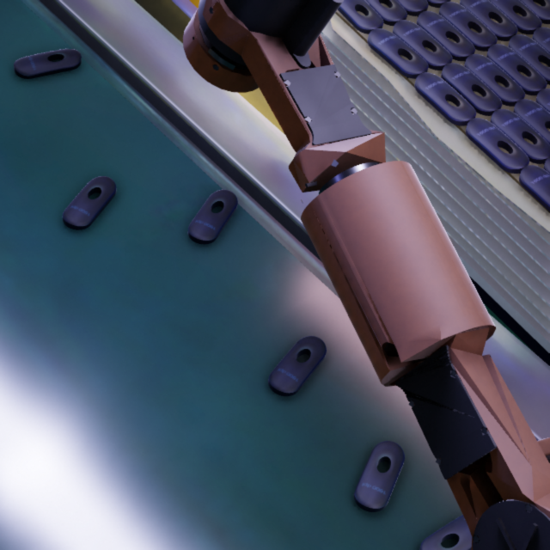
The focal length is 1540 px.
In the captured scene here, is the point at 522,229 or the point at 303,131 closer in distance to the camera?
the point at 303,131

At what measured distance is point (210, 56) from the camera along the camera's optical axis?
2.569 ft

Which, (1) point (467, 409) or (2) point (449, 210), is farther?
(2) point (449, 210)

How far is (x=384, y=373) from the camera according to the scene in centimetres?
70.6

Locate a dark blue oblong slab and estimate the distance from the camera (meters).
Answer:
[462,77], 1.147 meters

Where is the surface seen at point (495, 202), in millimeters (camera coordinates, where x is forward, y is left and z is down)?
(1113, -160, -53)

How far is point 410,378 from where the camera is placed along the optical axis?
71.4cm

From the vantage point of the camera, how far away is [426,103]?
1.138 metres

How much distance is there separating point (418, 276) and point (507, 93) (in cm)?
47.6

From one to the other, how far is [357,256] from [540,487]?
0.437ft

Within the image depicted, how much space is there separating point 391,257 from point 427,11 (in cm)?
53.3

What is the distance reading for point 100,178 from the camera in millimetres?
1189

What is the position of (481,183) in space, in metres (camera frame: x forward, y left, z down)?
(1.124, -0.151, -0.067)

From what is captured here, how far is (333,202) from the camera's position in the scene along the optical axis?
0.716m

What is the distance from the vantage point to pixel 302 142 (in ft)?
2.443

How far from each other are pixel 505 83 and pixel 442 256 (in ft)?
1.562

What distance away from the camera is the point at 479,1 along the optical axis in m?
1.208

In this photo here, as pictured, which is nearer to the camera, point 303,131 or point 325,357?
point 303,131
